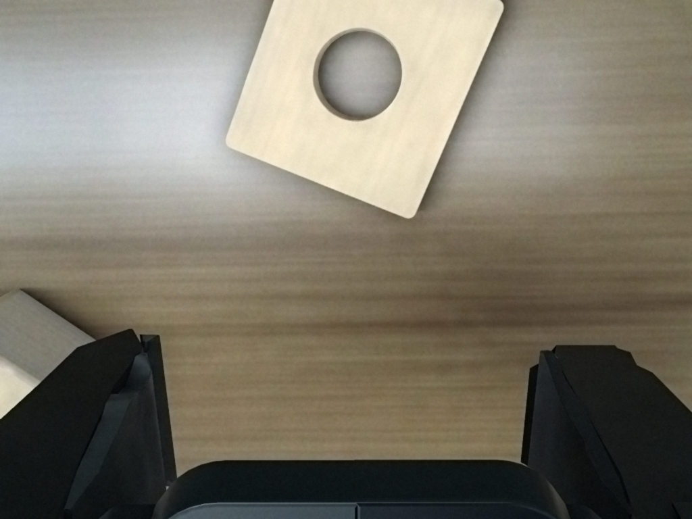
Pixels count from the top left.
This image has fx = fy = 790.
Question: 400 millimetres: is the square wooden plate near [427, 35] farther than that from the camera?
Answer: No

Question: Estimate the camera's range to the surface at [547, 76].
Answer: 166 millimetres

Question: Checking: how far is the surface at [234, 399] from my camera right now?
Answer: 188 millimetres

